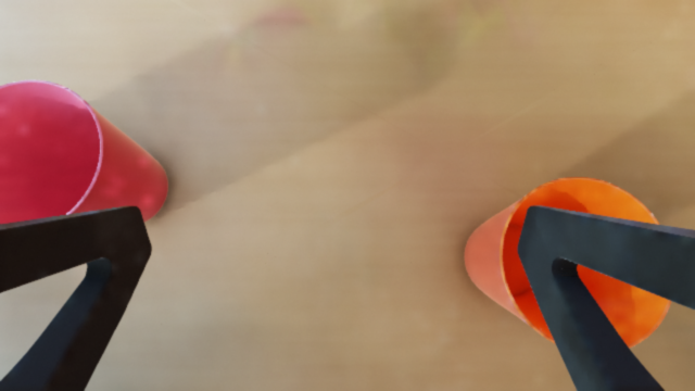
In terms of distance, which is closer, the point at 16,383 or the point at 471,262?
the point at 16,383

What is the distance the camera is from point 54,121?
0.190 metres

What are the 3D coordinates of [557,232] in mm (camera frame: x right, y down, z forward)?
(46, 8, 74)

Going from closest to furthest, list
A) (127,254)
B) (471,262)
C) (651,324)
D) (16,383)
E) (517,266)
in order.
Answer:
(16,383) < (127,254) < (651,324) < (471,262) < (517,266)

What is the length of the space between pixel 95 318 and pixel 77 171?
20.0 centimetres

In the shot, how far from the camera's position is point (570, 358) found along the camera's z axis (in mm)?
70

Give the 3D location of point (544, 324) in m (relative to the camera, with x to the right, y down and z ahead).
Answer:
(0.100, 0.066, 0.172)

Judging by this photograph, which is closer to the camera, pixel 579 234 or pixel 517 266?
pixel 579 234

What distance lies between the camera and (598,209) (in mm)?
170

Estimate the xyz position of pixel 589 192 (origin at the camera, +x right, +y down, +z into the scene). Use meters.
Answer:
(0.118, -0.001, 0.164)

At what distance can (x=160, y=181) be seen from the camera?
221mm

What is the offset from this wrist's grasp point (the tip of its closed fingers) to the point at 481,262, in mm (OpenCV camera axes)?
(75, 27, 92)

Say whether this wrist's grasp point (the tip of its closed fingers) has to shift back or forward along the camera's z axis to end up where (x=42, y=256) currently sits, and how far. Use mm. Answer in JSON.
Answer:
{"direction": "back", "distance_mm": 29}

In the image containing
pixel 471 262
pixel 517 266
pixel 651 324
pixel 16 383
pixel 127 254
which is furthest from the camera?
pixel 517 266

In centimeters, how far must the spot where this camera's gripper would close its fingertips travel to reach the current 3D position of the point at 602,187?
14.0

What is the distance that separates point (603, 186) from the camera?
15.6 cm

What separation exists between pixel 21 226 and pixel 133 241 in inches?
1.11

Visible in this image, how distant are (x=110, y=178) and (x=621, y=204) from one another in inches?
9.66

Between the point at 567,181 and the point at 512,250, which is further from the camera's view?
the point at 512,250

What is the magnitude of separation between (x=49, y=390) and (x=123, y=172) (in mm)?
139

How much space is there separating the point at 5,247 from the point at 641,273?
10.1 centimetres

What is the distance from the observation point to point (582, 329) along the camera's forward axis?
2.66 inches

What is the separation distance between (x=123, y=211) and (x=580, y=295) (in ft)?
0.343

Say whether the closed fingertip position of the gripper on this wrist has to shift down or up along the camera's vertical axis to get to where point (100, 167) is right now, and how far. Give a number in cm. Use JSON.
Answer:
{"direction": "up", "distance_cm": 2.1}

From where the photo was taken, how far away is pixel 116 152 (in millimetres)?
169

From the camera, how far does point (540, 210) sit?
0.080m

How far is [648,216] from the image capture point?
0.152 m
